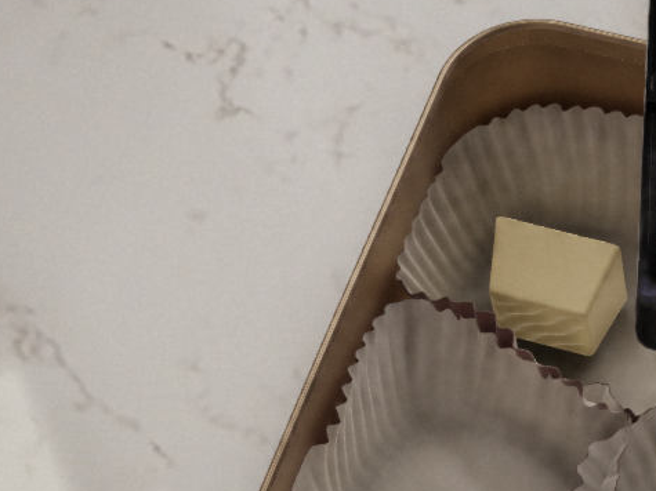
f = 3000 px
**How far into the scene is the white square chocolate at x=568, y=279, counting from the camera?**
about 62.9 centimetres

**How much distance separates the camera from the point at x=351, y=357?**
about 62.0 centimetres

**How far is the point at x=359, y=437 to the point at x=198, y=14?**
about 13.6 centimetres

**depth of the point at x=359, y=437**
about 62.7 centimetres

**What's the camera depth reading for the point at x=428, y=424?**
about 64.0 centimetres

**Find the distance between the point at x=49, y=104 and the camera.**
about 70.4 centimetres

